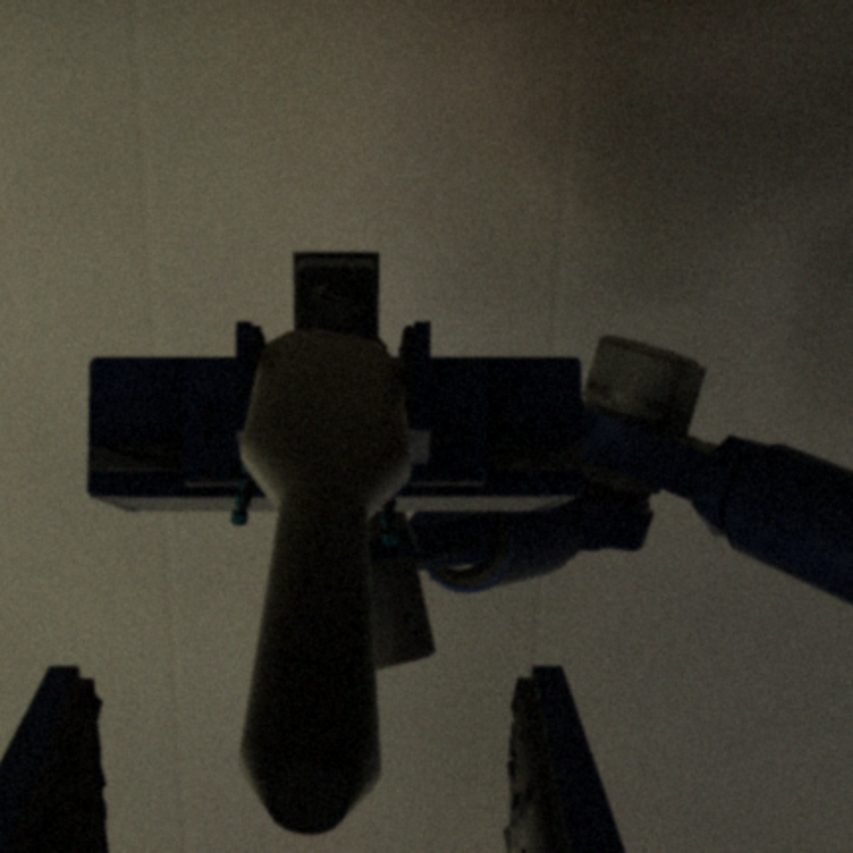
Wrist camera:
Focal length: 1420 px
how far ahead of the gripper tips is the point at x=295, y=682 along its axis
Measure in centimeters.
roughly 1.2 centimeters
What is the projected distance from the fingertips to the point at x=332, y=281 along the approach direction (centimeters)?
roughly 26.8 centimeters
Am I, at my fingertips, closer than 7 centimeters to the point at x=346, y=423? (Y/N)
N
